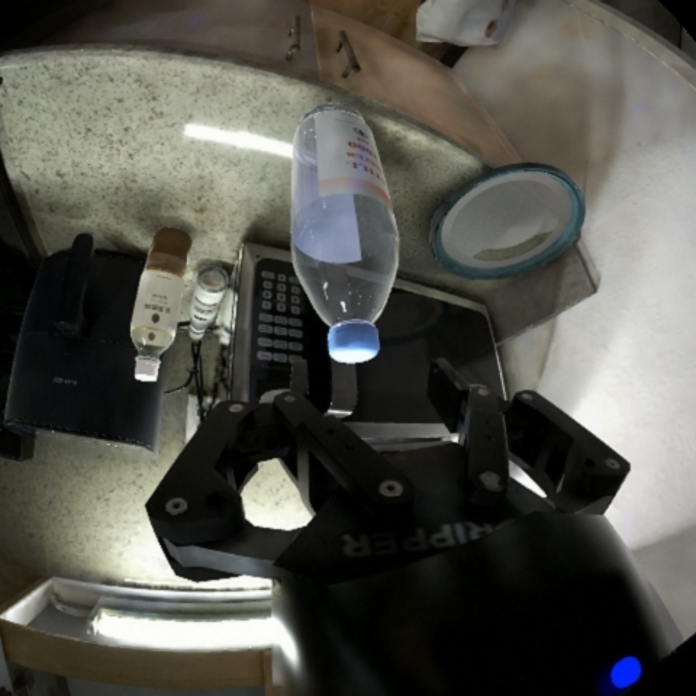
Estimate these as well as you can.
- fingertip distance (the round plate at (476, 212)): 15 inches
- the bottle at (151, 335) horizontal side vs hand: left
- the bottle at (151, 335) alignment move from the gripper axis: left by 8 inches, down by 2 inches
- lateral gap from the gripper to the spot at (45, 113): left by 12 inches
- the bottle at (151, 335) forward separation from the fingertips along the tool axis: 8 inches
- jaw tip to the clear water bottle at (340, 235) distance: 4 inches
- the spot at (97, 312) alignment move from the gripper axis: left by 13 inches, down by 1 inch
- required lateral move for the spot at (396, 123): right
